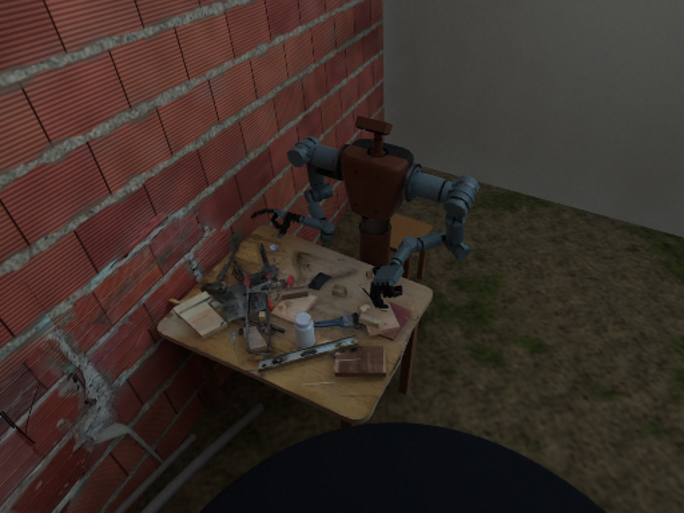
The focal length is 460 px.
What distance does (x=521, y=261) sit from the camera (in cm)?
327.5

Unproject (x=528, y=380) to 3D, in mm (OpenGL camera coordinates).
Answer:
(1041, -690, -2543)

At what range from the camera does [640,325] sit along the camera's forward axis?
9.233ft

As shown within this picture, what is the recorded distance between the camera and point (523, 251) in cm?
335.1

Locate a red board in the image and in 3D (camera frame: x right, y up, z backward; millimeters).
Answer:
(400, 311), at (247, -236, -1938)

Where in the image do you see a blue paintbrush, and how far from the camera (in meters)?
(344,322), 1.900 meters

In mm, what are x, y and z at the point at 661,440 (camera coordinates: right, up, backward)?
(1595, -916, -2269)

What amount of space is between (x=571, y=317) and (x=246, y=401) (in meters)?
2.05

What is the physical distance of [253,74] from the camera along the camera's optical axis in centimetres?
224.3

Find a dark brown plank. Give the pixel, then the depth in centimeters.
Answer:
[353, 357], 173.7 centimeters

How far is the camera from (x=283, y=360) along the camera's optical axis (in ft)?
5.74

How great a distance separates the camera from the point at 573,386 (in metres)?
2.50

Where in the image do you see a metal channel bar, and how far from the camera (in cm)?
[297, 356], 175.8 cm

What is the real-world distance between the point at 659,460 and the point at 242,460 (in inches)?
79.59

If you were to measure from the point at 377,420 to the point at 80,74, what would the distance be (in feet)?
6.54

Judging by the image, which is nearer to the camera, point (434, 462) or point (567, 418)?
point (434, 462)

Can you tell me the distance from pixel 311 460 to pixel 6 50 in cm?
132.6

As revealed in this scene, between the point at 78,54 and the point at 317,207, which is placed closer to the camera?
the point at 78,54

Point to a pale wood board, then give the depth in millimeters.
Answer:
(211, 325), 1882 millimeters

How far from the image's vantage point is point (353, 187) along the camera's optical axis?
201.2 cm

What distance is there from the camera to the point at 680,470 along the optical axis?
2156mm
